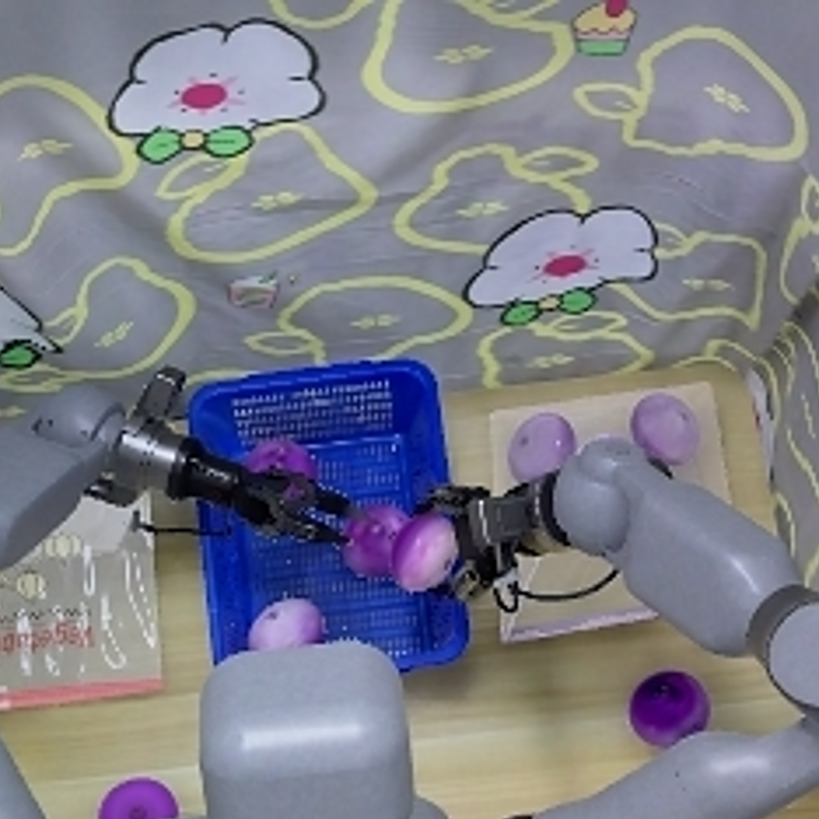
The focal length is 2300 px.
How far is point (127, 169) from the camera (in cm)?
209.4
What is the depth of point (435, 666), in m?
2.437
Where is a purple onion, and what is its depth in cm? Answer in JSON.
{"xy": [421, 547], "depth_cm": 224.0}
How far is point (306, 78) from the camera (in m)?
2.028
